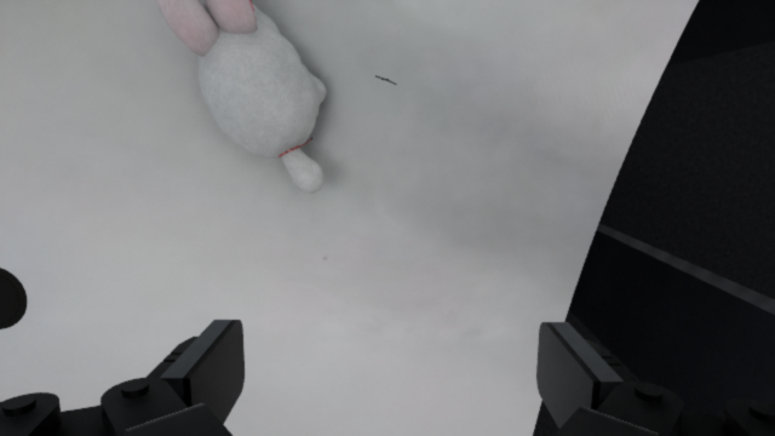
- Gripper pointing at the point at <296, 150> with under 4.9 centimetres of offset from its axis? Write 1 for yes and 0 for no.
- 0
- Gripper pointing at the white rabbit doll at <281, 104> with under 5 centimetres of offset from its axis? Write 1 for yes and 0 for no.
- 0
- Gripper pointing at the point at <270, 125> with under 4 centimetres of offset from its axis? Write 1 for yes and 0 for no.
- 0
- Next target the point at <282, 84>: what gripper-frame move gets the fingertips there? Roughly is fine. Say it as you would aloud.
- Left: seven centimetres, up: ten centimetres, forward: twenty-one centimetres
